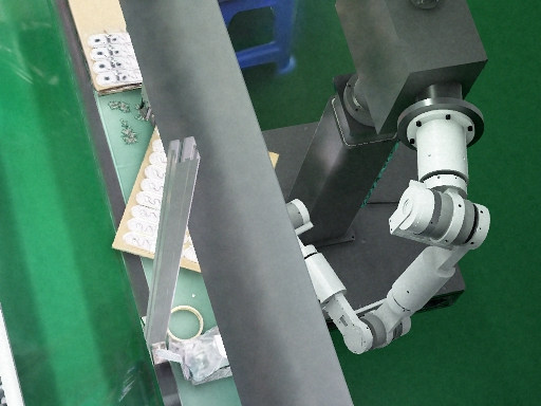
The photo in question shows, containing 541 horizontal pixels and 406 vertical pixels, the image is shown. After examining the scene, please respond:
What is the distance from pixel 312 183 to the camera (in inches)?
123.48

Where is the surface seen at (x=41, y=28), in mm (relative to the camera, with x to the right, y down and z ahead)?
(-583, -446, 3201)

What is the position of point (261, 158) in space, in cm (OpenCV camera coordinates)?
(-1.3, -6.3, 175.2)

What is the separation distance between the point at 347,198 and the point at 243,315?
1110 mm

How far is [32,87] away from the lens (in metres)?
3.131

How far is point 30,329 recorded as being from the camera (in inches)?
113.50

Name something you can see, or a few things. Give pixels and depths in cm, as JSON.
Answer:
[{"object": "white oval capsule", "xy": [145, 213], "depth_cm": 298.9}, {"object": "oval electronic module", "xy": [98, 54], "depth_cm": 313.5}]

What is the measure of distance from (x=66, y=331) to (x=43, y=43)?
76.4cm

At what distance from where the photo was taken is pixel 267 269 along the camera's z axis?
185.0 cm

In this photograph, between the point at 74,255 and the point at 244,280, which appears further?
the point at 74,255

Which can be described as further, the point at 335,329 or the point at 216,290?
the point at 335,329

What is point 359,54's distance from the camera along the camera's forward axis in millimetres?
2606

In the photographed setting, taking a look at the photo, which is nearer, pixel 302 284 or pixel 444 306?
pixel 302 284

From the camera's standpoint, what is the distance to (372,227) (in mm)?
3422

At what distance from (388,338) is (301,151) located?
1.024m

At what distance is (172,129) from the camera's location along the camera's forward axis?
229.1 cm

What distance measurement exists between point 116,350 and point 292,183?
791 mm

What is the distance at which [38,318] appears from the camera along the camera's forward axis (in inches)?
113.99
